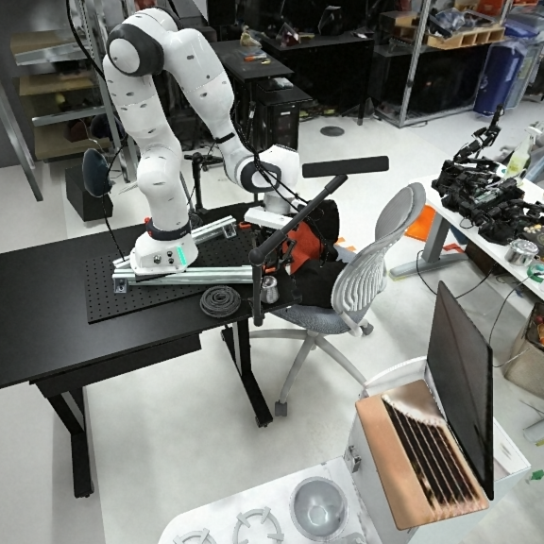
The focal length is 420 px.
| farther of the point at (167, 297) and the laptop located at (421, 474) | the point at (167, 297) |
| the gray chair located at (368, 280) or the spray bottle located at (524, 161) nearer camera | the gray chair |
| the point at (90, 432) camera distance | 1.83 metres |
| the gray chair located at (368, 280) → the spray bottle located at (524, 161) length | 1.14 metres |
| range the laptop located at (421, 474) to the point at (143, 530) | 1.16 metres |
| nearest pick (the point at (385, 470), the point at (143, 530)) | the point at (385, 470) |
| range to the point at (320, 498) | 1.24 metres |
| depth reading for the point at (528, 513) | 1.59 metres |
